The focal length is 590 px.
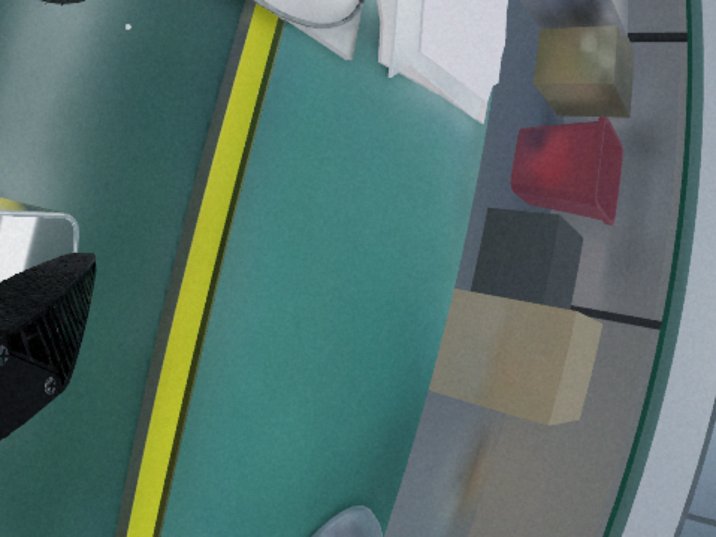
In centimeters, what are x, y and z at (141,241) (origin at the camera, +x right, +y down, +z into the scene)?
(-15.2, -1.8, 39.2)

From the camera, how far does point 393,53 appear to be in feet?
1.791

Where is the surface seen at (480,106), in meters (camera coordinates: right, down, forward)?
(0.158, -0.200, 0.708)

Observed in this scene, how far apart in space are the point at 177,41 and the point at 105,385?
0.255 metres

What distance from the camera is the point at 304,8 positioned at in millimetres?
445

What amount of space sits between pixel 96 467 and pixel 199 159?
0.805ft

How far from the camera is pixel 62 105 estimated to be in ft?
1.073

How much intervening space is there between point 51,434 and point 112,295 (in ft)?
0.357

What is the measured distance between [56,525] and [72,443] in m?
0.069

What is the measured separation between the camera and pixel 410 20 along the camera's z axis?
561mm

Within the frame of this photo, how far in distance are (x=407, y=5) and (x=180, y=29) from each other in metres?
0.264

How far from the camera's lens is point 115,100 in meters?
0.357

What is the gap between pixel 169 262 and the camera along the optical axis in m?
0.414

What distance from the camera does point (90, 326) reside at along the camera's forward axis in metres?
0.369

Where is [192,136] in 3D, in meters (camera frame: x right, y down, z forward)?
(-0.122, -0.097, 0.412)

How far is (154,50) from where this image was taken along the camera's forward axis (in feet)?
1.226

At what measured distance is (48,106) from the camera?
32.0cm
